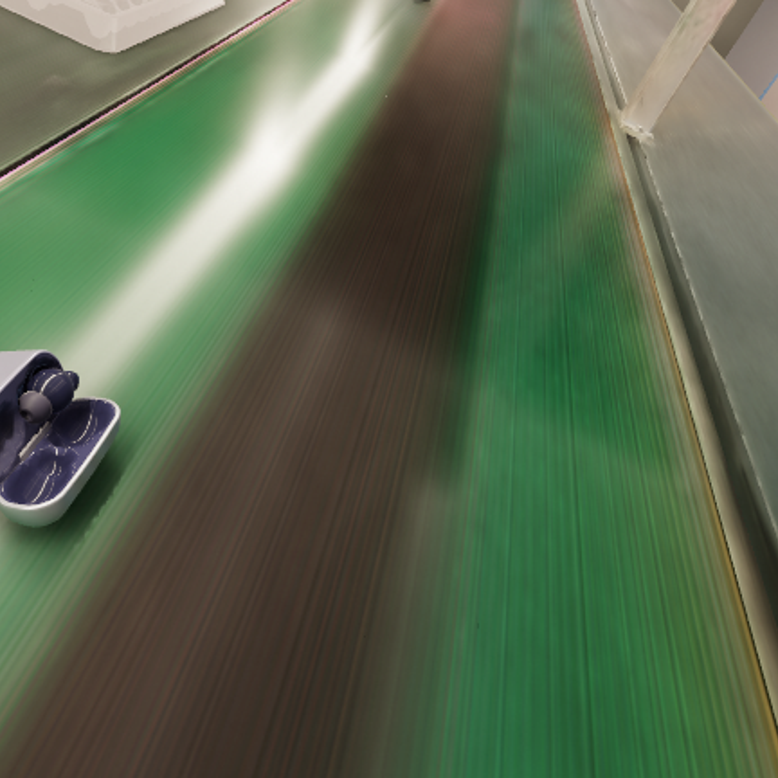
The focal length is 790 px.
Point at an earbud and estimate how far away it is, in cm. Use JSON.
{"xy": [54, 397], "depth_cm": 26.3}
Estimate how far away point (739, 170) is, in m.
1.01
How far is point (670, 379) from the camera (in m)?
0.49
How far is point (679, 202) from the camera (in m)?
0.80
